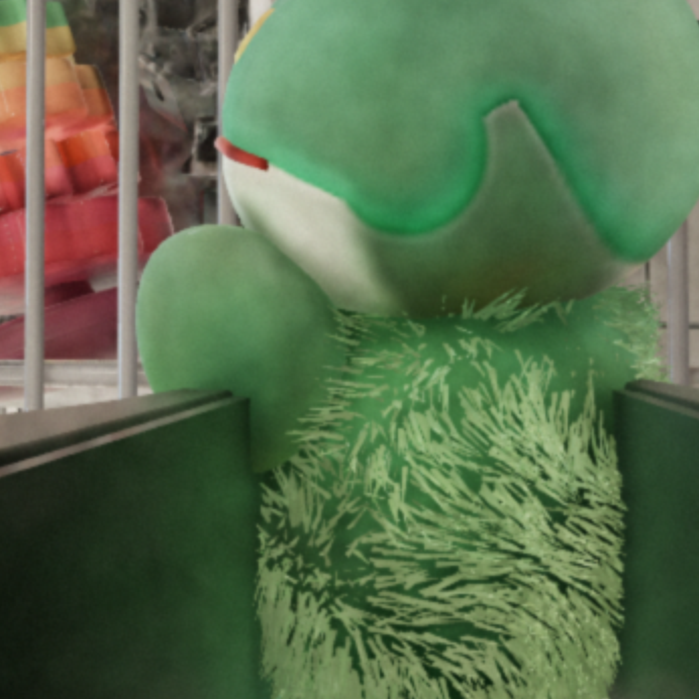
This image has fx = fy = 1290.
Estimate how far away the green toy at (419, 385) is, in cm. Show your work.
Actual span ≈ 3.2 cm
Opposite edges: (135, 332), (613, 422)
Span in pixels = √((613 - 135)² + (422 - 332)²) = 486 px
Depth = focal length · actual span / span in pixels = 1290 · 3.2 / 486 = 8.5 cm
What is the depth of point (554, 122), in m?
0.077
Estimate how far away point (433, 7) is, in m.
0.076
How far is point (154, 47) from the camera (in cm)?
76.5
